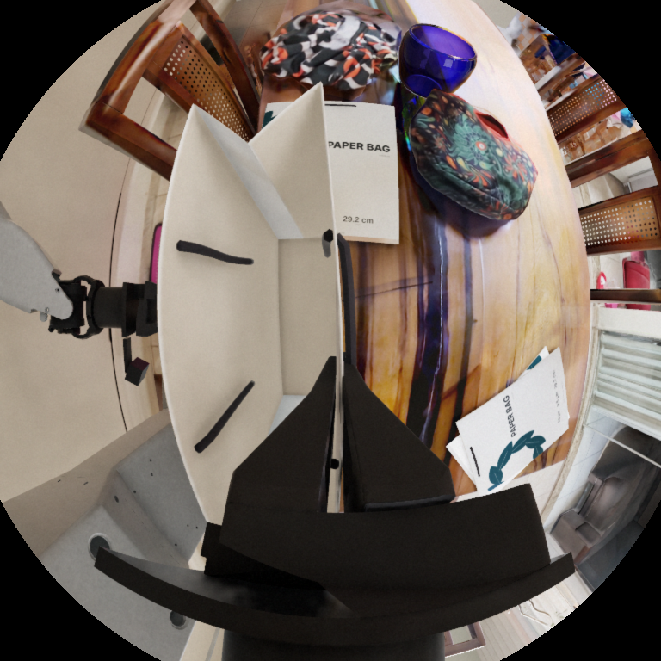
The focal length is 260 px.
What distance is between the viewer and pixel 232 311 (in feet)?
0.609

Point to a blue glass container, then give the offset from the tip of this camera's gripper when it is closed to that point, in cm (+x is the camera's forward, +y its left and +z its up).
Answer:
(438,65), offset (11.6, -17.8, 46.2)

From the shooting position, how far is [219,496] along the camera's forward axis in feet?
0.390

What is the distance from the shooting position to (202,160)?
0.334ft

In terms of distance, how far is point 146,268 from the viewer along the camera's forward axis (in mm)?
1153

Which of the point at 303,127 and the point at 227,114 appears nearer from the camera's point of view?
the point at 303,127

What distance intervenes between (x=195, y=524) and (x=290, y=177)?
46.9 cm

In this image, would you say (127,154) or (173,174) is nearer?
(173,174)

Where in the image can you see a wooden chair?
[159, 151]

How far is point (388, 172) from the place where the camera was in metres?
0.361

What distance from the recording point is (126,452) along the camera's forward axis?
0.252m

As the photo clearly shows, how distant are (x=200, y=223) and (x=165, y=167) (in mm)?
257

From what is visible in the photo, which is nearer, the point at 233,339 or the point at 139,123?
the point at 233,339

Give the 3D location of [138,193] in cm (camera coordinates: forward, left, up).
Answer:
(95.7, 103.1, 73.6)

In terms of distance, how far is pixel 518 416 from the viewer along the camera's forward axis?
0.403 m

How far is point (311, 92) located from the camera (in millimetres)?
77

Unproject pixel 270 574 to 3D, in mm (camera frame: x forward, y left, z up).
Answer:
(56, 20, -82)

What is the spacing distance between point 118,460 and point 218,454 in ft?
0.820

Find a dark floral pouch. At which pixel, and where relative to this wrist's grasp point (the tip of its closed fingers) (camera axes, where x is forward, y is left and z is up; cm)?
[455,133], offset (19.3, -21.2, 35.5)

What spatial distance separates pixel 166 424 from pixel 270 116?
0.577 metres
